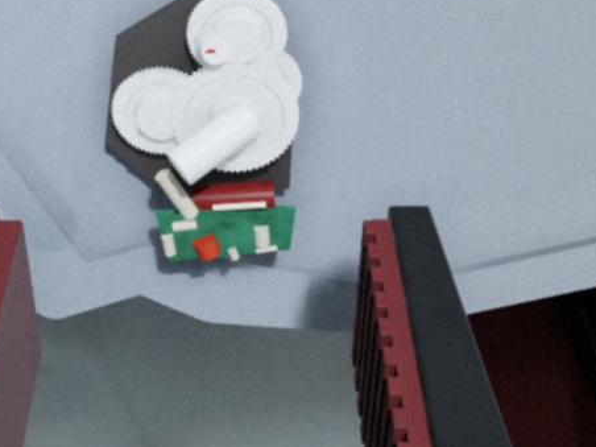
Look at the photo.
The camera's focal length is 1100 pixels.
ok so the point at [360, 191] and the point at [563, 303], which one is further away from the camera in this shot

When the point at [360, 191] and the point at [563, 303] are compared by camera distance, the farther is the point at [563, 303].

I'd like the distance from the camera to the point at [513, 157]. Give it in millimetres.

The range from the camera to the point at [513, 157] is 152mm.

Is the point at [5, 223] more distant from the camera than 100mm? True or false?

true

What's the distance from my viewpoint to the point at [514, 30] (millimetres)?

Looking through the camera, the point at [514, 30] is about 140mm away.

